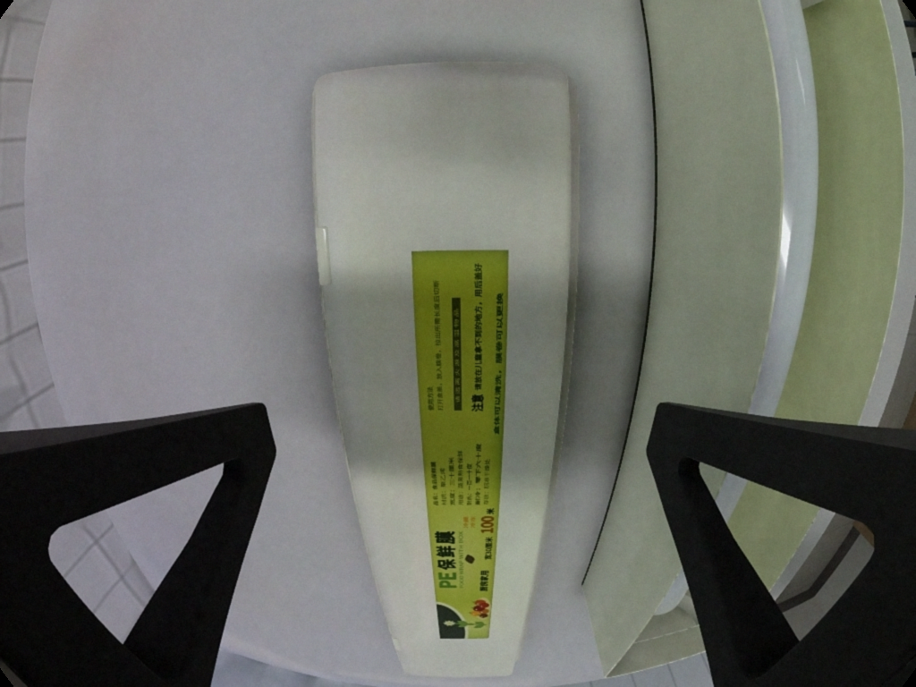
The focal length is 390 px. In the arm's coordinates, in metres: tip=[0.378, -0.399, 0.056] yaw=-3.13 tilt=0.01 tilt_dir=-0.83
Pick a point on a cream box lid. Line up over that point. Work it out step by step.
Cream box lid: at (437, 501)
Going straight down, the gripper lands at: (461, 363)
Error right in the image: about -0.010 m
Error up in the image: about -0.058 m
Image right, in the arm's axes = (cos(yaw), sin(yaw)) = (cos(-3.13), sin(-3.13)) = (-1.000, -0.012)
Image up, in the arm's axes = (-sin(yaw), cos(yaw)) = (0.012, -1.000)
Move = error right * image right + error up * image up = -0.010 * (-1.000, -0.012) + (-0.058) * (0.012, -1.000) = (0.009, 0.058) m
Goal = tip + move = (0.378, -0.399) + (0.009, 0.058) = (0.387, -0.341) m
Length of the move = sqrt(0.009^2 + 0.058^2) = 0.059 m
Lined up before the move (within 0.02 m)? 0.059 >= 0.02, so no
